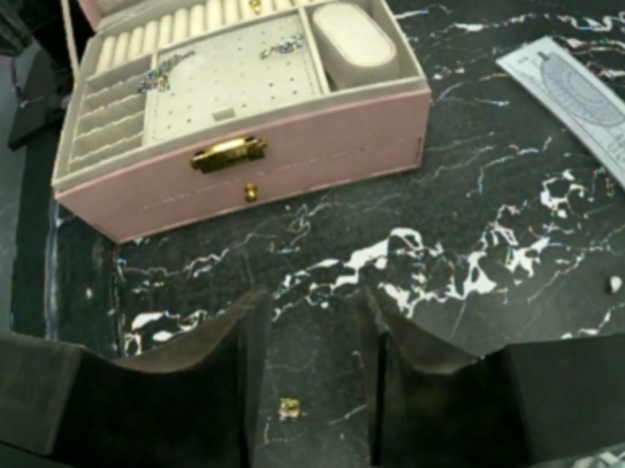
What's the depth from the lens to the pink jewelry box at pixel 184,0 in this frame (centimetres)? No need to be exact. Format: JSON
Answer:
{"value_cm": 27}
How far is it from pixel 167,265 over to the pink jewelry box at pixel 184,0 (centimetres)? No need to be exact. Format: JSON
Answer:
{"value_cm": 21}
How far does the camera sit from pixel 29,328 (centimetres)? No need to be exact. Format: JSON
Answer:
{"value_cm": 26}
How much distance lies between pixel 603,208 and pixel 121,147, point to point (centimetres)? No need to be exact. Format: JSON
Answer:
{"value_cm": 33}
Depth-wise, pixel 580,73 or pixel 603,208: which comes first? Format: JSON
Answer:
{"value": "pixel 603,208"}
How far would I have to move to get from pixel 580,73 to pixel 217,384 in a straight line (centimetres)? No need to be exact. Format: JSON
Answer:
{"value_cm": 37}
